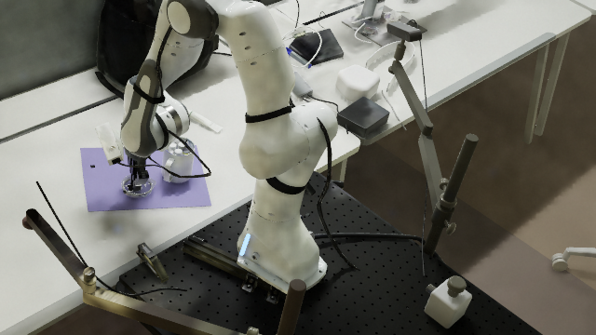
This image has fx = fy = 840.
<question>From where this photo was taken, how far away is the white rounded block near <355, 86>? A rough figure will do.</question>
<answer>2.7 m.</answer>
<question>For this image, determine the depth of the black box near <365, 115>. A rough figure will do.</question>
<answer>2.7 m.</answer>
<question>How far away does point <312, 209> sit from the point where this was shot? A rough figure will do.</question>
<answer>2.2 m.</answer>
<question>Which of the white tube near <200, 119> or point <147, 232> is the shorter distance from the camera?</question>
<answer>Point <147, 232>.</answer>
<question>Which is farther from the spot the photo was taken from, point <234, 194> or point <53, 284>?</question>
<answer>Point <234, 194>.</answer>
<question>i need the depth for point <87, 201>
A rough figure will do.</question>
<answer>2.2 m.</answer>
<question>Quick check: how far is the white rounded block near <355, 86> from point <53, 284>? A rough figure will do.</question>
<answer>1.2 m.</answer>
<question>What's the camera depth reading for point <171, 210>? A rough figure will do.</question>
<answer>2.2 m.</answer>
